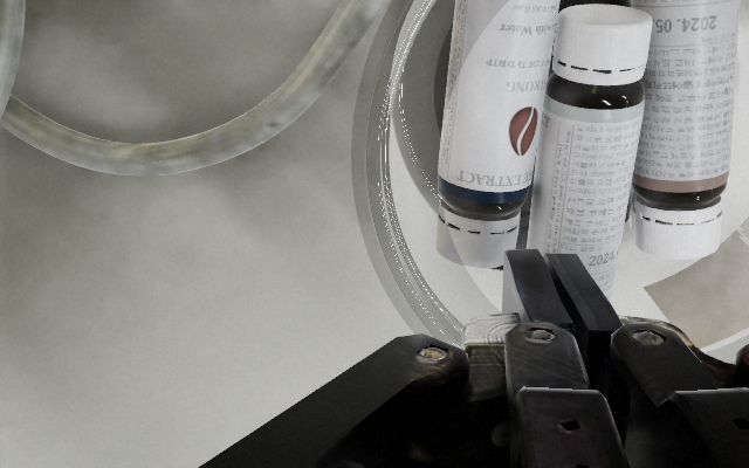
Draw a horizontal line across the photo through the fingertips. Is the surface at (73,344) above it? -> No.
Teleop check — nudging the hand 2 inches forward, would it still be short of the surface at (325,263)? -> Yes.
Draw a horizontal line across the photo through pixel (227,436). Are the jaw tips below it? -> No.
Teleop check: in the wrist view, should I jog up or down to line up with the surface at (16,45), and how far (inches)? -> 2.0 up
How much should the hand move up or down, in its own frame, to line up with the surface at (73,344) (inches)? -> 2.1 down
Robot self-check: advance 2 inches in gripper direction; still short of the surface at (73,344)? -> Yes.
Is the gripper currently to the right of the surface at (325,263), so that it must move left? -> Yes.
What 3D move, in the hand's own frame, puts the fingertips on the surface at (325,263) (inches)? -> 2.0 left, 1.0 down and 2.9 forward
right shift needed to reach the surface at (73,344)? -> No.
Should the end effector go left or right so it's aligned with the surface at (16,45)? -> left
